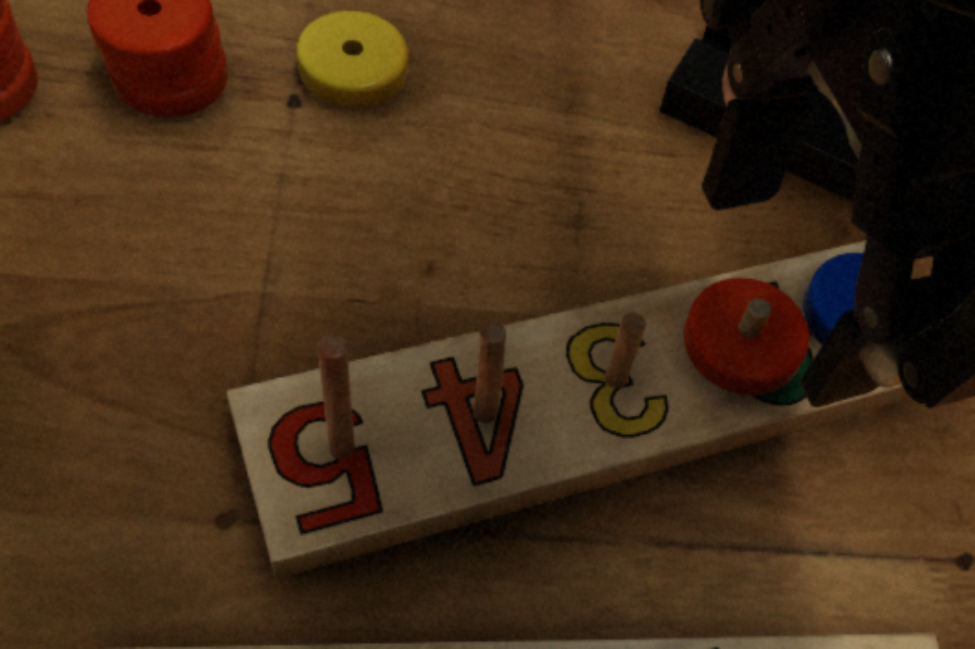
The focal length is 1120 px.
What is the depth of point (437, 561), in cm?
30.7
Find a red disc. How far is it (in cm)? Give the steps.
Location: (783, 340)
Opposite edges: (690, 308), (800, 363)
Span in pixels = sqrt((800 - 690)^2 + (363 - 308)^2) = 123 px
Real span: about 3.6 cm
Depth = focal length * real span / span in pixels = 1120 * 3.6 / 123 = 32.8 cm
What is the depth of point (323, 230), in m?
0.353
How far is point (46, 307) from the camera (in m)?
0.327
